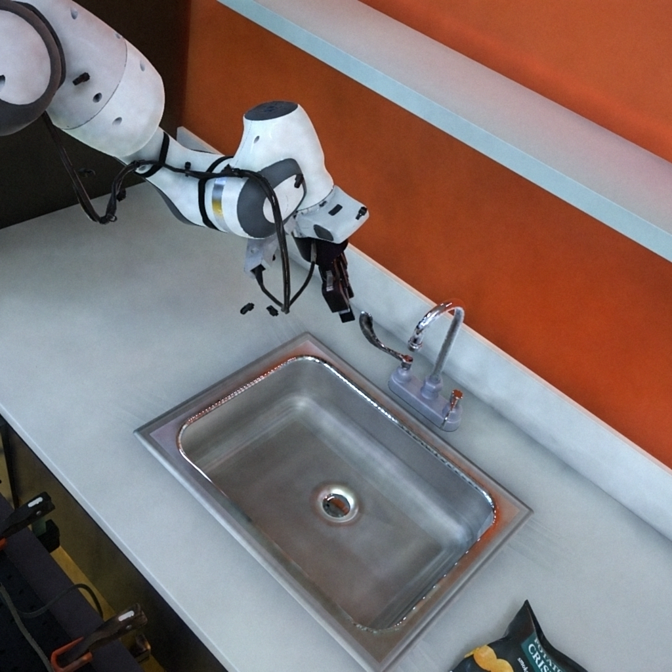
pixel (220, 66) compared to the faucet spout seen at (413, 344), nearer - The faucet spout seen at (413, 344).
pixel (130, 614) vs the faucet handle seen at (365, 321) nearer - Pixel (130, 614).
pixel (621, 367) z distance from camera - 105.9 centimetres.
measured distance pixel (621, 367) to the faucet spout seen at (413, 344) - 30.2 centimetres.
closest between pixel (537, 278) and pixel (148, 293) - Pixel (537, 278).
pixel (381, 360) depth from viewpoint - 127.5 centimetres.
